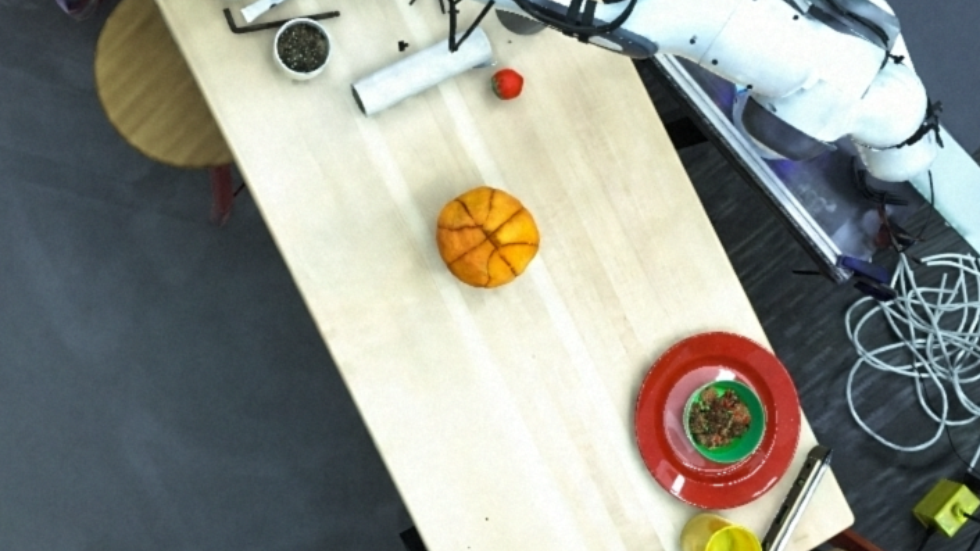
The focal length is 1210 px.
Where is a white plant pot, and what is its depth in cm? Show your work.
Pixel: (290, 45)
Edges: (302, 18), (302, 80)
Size in the image = 80 - 18 = 62 px
True size ≈ 8.6 cm
Depth = focal length · true size / size in the image = 1210 · 8.6 / 62 = 167.8 cm
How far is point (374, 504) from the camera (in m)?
2.66
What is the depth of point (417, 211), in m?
1.74
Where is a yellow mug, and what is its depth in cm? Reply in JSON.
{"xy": [703, 535], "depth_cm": 171.0}
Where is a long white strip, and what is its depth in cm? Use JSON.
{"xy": [253, 11], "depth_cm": 170.1}
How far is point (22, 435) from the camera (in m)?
2.55
